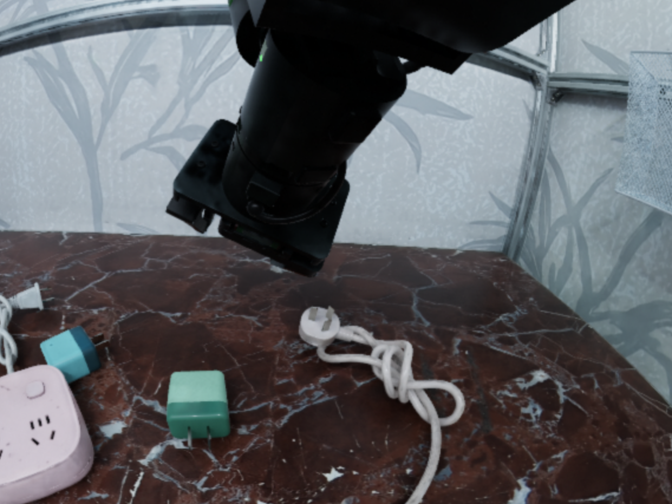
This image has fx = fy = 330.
- the green plug at pixel (x=202, y=398) camera distance: 19.3 centimetres.
- the white mesh basket at pixel (x=631, y=116) camera distance: 26.7 centimetres.
- the blue plug at pixel (x=79, y=360) camera distance: 19.9 centimetres.
- the pink square power strip at pixel (x=10, y=424) camera distance: 11.7 centimetres.
- the beige round power strip cord at pixel (x=419, y=495) camera distance: 15.6 centimetres.
- the knotted white cord at pixel (x=33, y=299) camera distance: 25.1 centimetres.
